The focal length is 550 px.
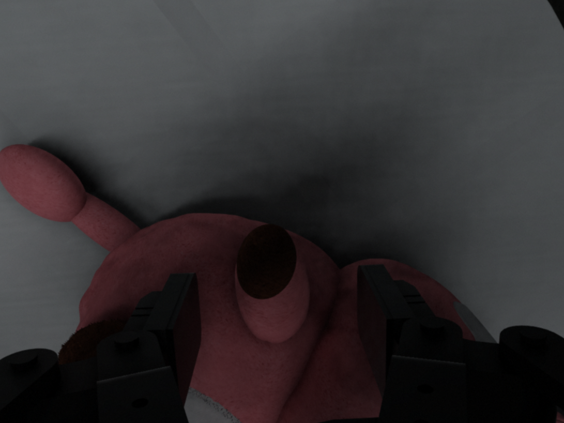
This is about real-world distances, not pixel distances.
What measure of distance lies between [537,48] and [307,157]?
0.106 meters

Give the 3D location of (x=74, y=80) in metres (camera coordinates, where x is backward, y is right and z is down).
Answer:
(-0.228, -0.086, -0.054)

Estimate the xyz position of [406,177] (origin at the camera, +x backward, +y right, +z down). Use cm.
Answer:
(-24.8, 5.6, -1.5)

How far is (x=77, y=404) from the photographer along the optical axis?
0.105 m

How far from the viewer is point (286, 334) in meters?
0.182

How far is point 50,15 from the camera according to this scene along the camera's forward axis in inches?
8.60

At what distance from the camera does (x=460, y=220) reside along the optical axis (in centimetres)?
25.7

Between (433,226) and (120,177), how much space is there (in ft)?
0.475

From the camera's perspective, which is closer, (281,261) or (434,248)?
(281,261)

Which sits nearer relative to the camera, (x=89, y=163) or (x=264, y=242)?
(x=264, y=242)

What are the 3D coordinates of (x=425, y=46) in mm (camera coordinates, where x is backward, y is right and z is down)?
(-228, 59, -68)

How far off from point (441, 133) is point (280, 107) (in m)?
0.071

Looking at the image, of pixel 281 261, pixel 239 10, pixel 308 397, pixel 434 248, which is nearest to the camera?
pixel 281 261

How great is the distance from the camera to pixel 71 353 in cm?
17.2

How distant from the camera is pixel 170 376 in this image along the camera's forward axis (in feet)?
0.295

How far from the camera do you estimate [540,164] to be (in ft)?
0.814

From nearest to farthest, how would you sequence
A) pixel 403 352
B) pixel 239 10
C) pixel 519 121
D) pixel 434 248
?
pixel 403 352, pixel 239 10, pixel 519 121, pixel 434 248

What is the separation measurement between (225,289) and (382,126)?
10.5 centimetres

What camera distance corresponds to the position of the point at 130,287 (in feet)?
0.622

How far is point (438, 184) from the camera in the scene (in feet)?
0.820

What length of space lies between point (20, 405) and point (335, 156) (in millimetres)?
173

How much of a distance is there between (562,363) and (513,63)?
0.547ft

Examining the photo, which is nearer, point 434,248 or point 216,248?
point 216,248
